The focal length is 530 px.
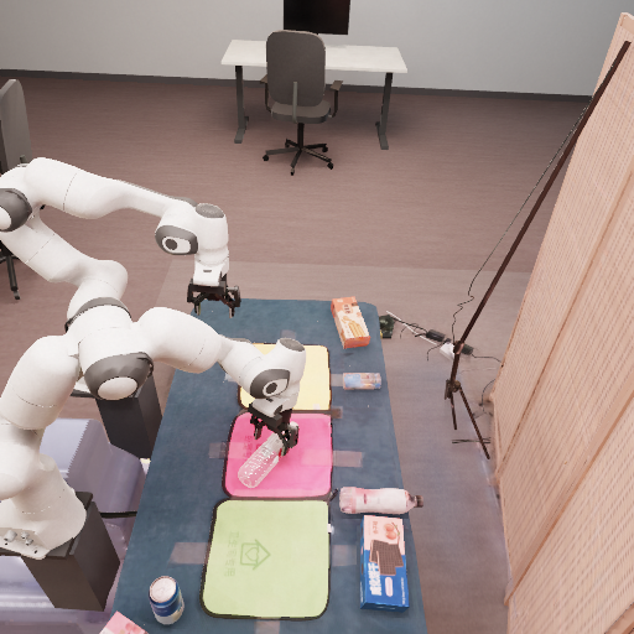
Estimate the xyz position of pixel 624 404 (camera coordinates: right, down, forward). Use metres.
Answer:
(0.725, 0.206, 1.246)

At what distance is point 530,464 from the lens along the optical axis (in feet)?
6.224

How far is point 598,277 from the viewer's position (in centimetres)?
153.3

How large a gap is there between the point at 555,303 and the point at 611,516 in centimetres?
87.9

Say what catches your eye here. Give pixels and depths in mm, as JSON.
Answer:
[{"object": "orange biscuit box", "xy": [352, 328], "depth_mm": 1876}, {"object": "blue drink can", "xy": [165, 588], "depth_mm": 1119}, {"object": "green mat", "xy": [248, 541], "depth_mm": 1315}, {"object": "clear water bottle", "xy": [273, 456], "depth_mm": 1446}]

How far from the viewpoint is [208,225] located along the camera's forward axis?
129.3 centimetres

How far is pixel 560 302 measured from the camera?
1827mm

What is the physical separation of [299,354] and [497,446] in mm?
1481

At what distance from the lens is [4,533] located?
4.142 feet

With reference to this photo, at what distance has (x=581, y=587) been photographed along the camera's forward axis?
1.238 m

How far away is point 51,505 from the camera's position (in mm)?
1209

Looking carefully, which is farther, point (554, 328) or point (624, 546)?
point (554, 328)

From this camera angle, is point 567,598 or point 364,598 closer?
point 364,598

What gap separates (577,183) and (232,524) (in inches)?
61.14

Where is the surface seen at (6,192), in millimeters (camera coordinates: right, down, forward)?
(-714, -286, 1217)

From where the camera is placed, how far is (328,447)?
5.052 ft

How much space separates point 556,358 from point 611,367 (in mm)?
417

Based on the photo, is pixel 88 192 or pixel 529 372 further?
pixel 529 372
